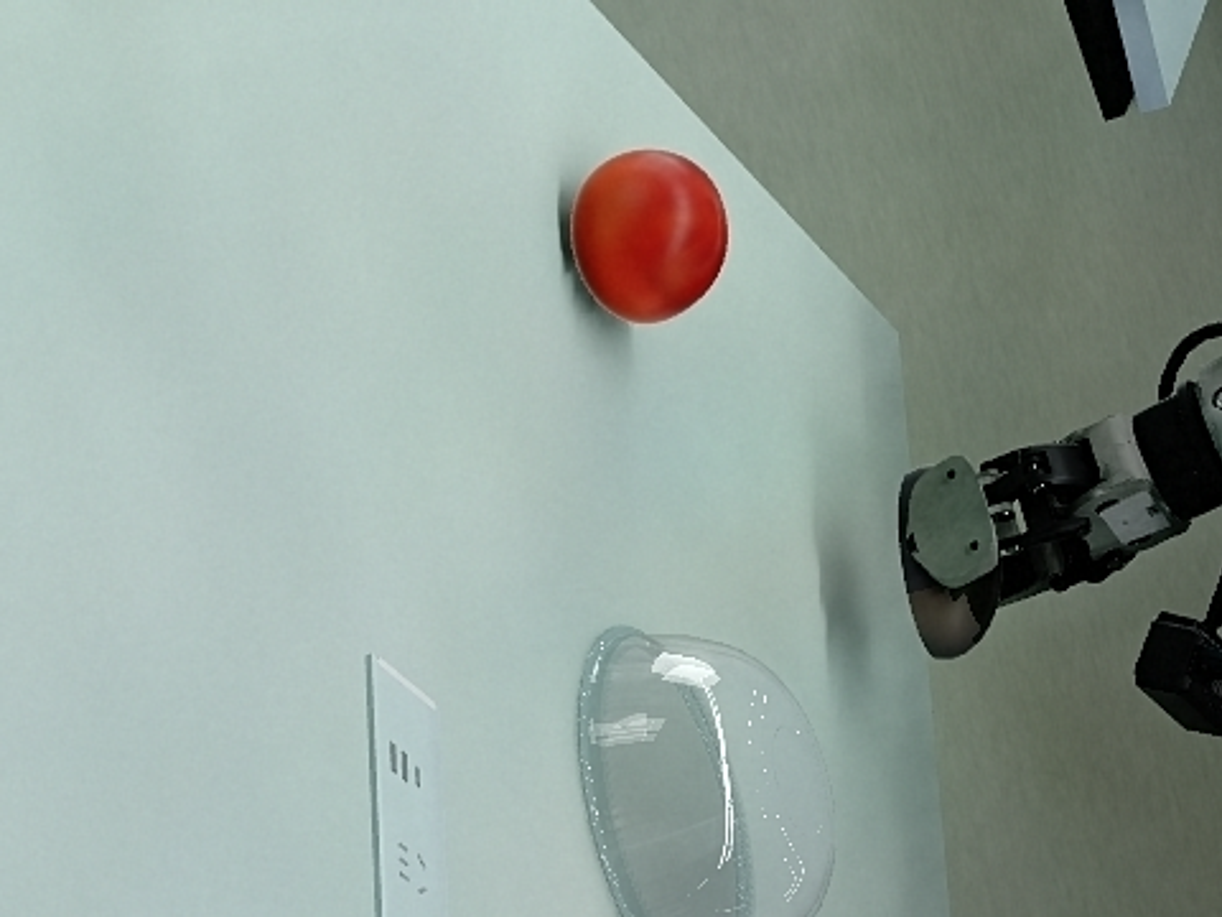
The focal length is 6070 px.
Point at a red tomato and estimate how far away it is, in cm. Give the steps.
Location: (645, 222)
Edge pixels: (649, 147), (649, 323)
Size in the image = 323 − 147 = 176 px
Actual size ≈ 7.9 cm
Depth = focal length × actual size / size in the image = 6070 × 7.9 / 176 = 272.5 cm
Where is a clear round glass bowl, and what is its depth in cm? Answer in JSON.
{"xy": [673, 717], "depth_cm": 258.6}
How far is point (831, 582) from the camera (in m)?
2.936
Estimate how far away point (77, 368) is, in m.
2.232
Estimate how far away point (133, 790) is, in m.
2.187
